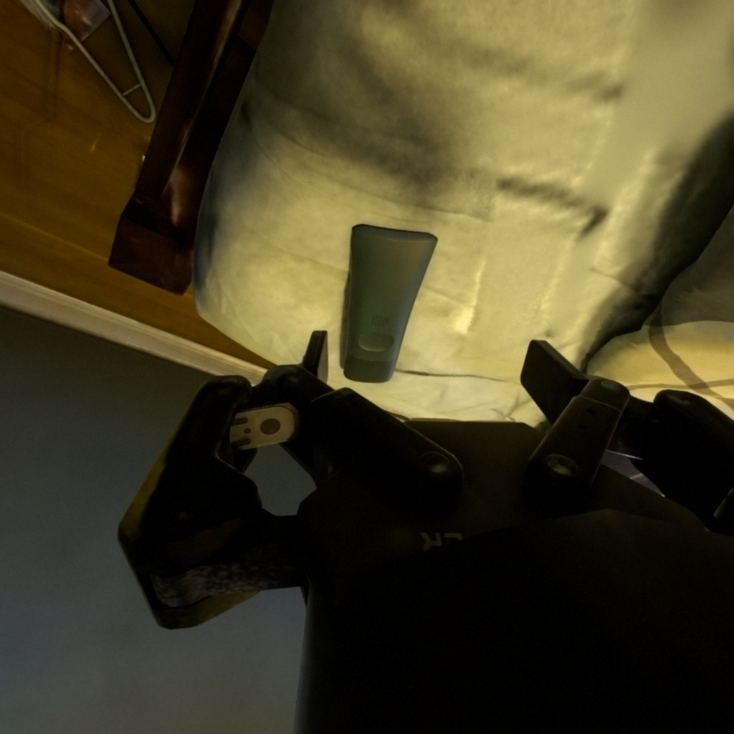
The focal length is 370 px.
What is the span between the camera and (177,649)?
1.117m

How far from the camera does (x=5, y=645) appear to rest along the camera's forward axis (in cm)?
91.3

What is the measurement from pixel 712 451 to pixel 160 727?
1.522m

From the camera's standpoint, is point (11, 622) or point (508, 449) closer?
point (508, 449)

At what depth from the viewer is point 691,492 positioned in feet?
0.327

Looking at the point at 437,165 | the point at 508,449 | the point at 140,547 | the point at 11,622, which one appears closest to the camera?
the point at 140,547

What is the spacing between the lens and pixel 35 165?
85.9cm

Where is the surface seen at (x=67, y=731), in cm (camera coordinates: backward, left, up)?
(-92.4, 75.5, -92.0)

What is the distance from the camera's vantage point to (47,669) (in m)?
0.941

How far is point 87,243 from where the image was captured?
105.8 cm

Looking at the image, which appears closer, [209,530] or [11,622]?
[209,530]

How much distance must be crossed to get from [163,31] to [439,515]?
912mm

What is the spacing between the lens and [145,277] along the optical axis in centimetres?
45.6

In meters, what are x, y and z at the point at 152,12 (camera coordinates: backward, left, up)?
(-0.616, 0.361, 0.597)

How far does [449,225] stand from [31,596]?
54.74 inches

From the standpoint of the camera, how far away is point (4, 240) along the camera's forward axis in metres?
1.059

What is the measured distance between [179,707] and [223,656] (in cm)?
15.4
